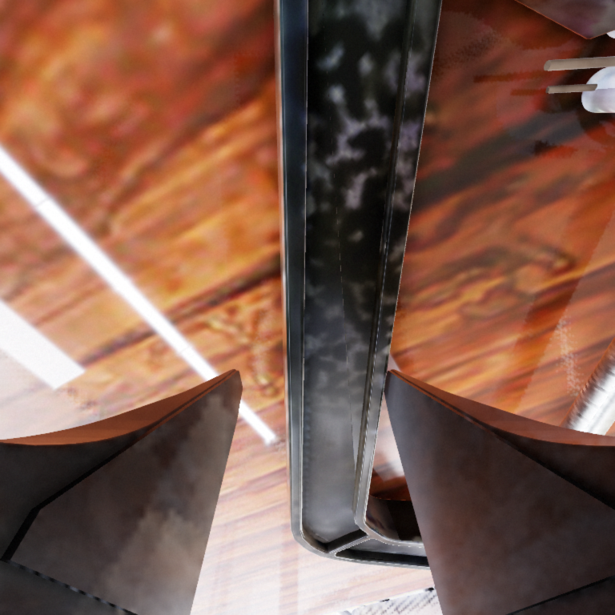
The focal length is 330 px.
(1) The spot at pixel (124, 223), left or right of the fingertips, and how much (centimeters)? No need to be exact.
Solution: About 6cm left, I think.
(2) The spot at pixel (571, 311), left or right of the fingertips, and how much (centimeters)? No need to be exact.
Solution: About 10cm right, I think.
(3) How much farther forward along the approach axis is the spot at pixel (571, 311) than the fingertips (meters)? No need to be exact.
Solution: 0.02m or so.
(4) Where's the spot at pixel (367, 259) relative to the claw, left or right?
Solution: Easy: right.
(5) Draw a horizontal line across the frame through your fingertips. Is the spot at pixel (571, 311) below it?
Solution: No.
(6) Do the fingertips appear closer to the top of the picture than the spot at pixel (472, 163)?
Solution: No.
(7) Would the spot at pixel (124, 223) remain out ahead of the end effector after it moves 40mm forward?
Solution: no
